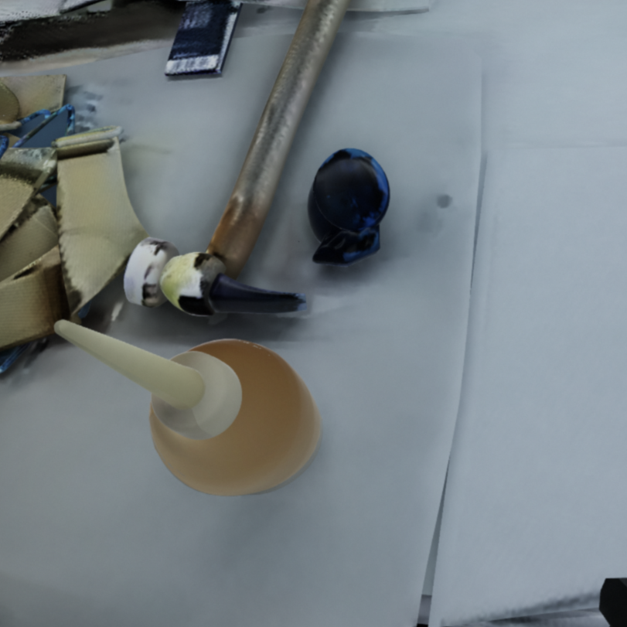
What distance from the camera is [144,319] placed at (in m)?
0.33

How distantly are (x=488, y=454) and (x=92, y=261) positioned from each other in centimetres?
24.3

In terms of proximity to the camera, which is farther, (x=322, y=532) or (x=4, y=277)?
(x=4, y=277)

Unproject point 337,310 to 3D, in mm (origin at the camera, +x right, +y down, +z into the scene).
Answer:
(13, -2, 310)

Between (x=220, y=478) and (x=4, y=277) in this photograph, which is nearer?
(x=220, y=478)

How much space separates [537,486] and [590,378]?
60 millimetres

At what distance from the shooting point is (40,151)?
35.0 centimetres

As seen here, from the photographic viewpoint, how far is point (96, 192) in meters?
0.34

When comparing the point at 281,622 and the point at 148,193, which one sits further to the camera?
the point at 148,193

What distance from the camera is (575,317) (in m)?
0.29

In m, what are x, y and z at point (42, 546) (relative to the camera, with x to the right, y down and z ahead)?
(-0.145, 0.124, 0.294)

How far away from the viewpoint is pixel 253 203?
0.31 meters

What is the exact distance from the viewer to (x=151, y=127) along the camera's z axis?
14.57 inches

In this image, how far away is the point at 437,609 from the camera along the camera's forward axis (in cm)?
25.9

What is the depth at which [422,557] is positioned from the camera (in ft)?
0.86

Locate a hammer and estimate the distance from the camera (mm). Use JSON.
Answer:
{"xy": [164, 281], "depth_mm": 299}

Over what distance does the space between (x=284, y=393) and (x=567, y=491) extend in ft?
0.49

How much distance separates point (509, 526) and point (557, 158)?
20.3 cm
